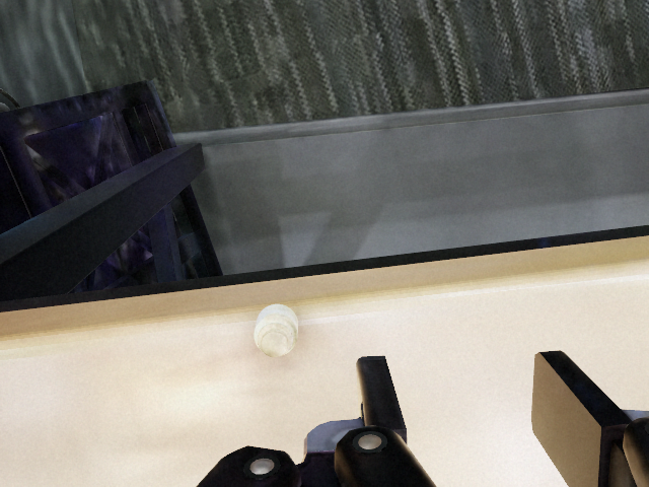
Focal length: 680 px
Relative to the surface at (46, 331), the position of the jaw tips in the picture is lower.
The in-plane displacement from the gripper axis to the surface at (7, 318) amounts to 14.9cm left and 1.4cm down.
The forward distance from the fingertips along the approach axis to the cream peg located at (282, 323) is 5.2cm.
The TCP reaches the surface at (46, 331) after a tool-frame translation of 12.6cm left, 1.1cm down and 7.2cm forward.
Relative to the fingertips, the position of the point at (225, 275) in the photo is higher.
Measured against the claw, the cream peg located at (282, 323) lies left.
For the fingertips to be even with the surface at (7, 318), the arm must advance 9.3cm.
